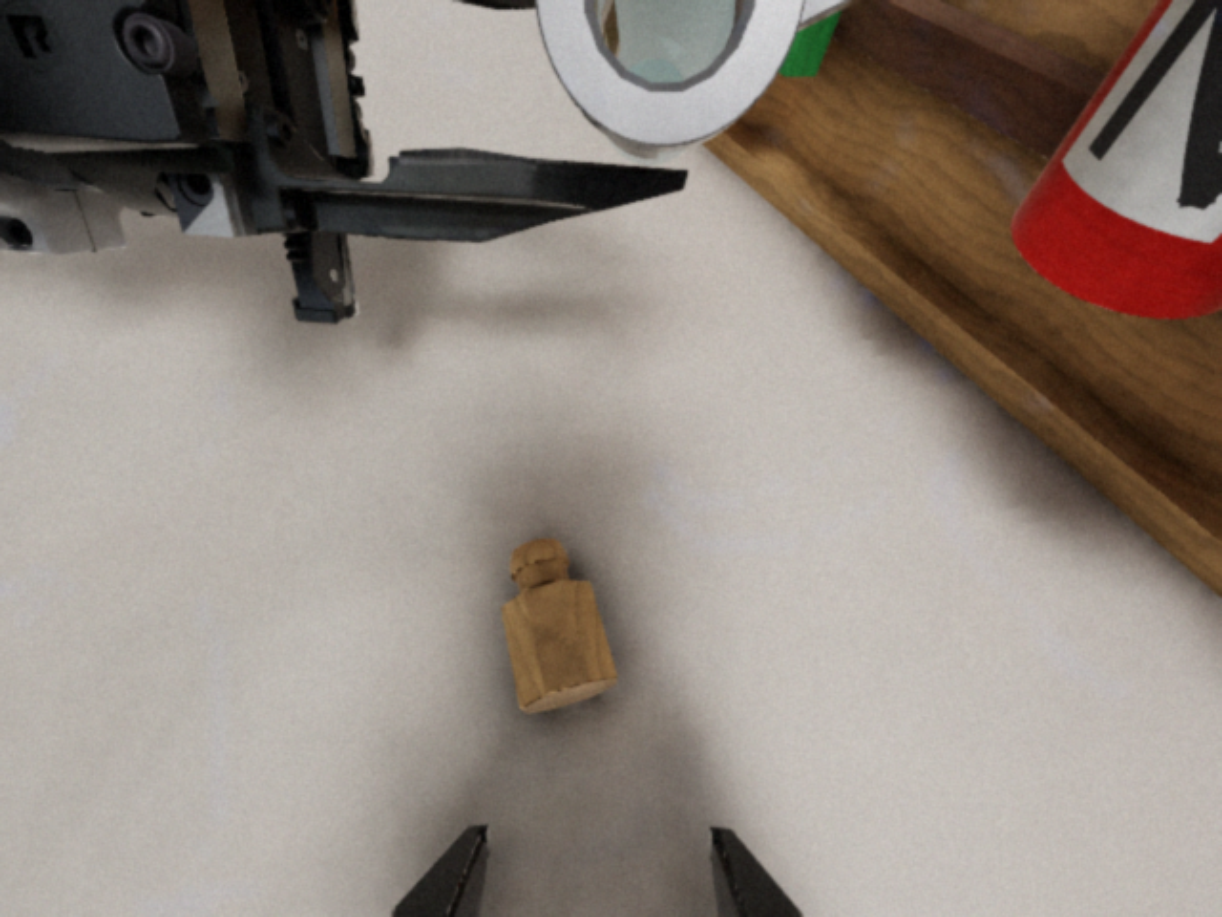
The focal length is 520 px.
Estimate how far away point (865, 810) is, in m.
0.11
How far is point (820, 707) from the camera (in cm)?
12.0
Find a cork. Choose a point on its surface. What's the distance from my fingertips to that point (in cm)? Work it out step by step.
Where the fingertips would meet: pixel (599, 829), depth ≈ 8.4 cm
Cork: pixel (573, 633), depth ≈ 10.8 cm
Ahead = object depth − fingertip depth = 10.8 − 8.4 = 2.4 cm
Right of the fingertips ≈ -0.6 cm
Down from the fingertips ≈ -2.4 cm
Total distance = √(ahead² + right² + down²) = √(2.4² + (-0.6)² + (-2.4)²) = 3.4 cm
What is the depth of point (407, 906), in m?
0.07
